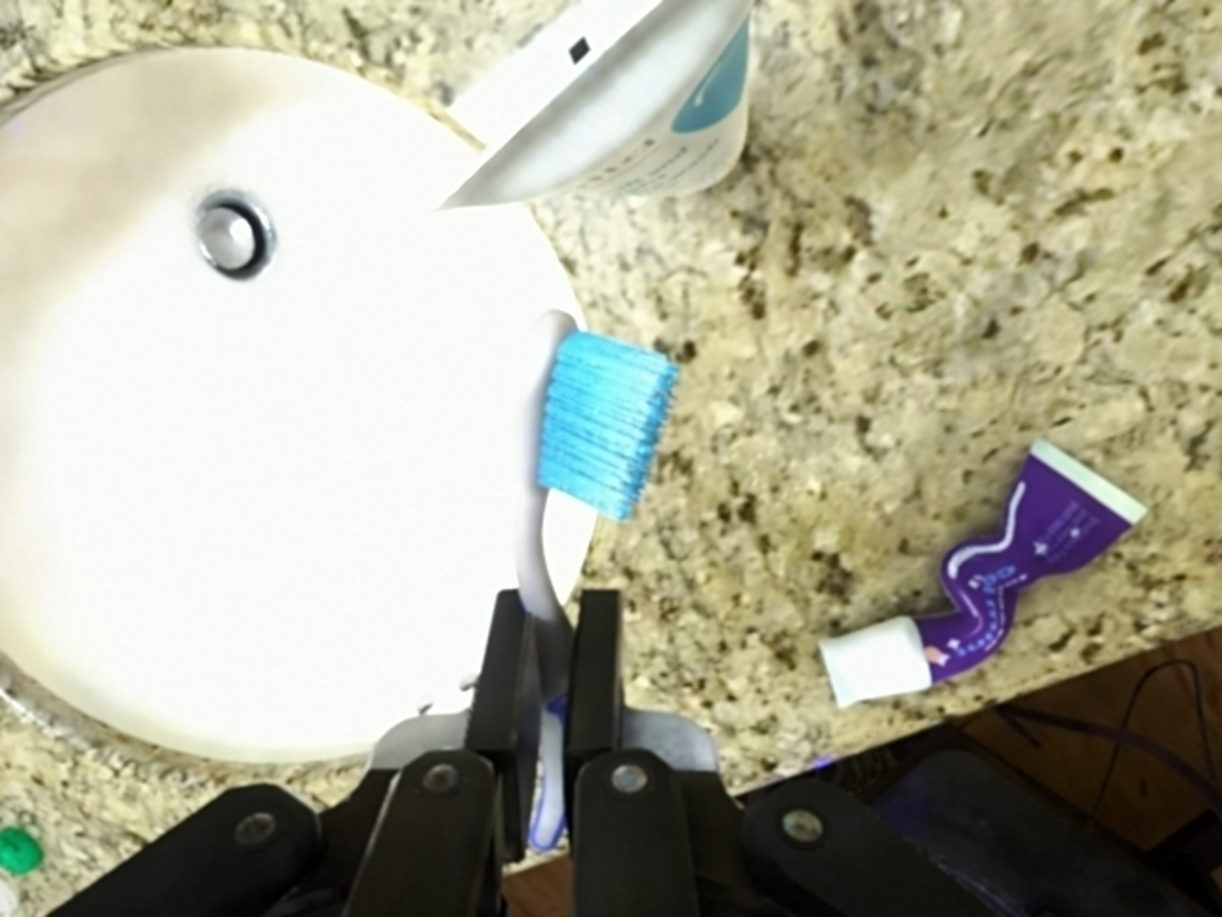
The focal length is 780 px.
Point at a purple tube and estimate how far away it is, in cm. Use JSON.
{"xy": [1057, 529], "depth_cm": 29.8}
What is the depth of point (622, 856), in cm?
7.9
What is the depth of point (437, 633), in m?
0.49
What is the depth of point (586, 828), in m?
0.08
